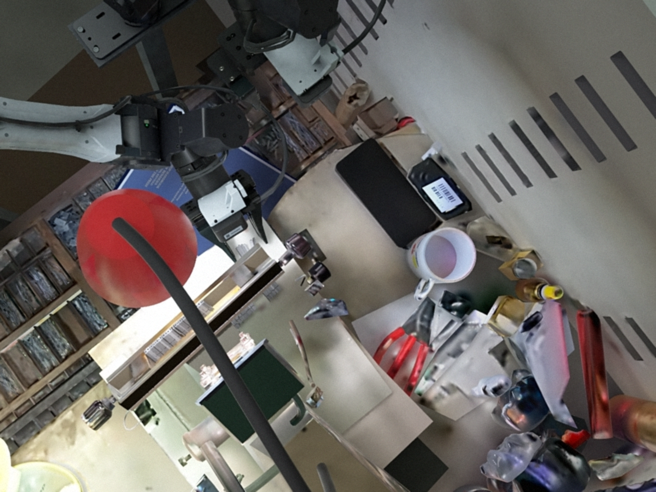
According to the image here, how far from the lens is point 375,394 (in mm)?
1084

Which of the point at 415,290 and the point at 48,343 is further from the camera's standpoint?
the point at 48,343

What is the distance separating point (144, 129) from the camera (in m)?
0.924

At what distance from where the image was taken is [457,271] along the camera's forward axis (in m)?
1.179

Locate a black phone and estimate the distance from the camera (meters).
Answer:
(359,168), 1.202 meters

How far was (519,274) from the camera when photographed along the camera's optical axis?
3.670ft

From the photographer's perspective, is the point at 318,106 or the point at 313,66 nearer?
the point at 313,66

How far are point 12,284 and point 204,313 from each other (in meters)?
0.607

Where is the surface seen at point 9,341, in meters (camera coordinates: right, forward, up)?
(-0.563, 1.344, -0.169)

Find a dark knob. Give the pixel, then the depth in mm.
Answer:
(301, 245), 929 mm

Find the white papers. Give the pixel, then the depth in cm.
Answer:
[469,365], 120.9 cm

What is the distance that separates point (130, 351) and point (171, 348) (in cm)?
14.0

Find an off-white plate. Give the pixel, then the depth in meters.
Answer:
(371, 433), 1.083 meters

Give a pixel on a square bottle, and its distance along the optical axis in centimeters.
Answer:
(523, 268), 111.9 centimeters

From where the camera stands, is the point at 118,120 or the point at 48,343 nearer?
the point at 118,120

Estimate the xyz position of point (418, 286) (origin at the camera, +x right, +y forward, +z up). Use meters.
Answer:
(0.141, 1.183, -0.063)

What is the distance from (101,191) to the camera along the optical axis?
141.2 centimetres

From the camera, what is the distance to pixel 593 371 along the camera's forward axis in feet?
3.639

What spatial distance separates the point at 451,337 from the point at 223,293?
422mm

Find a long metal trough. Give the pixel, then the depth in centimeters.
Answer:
(228,303), 91.5 centimeters

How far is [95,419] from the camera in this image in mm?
886

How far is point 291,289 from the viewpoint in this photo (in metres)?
1.080

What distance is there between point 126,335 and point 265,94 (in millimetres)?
595
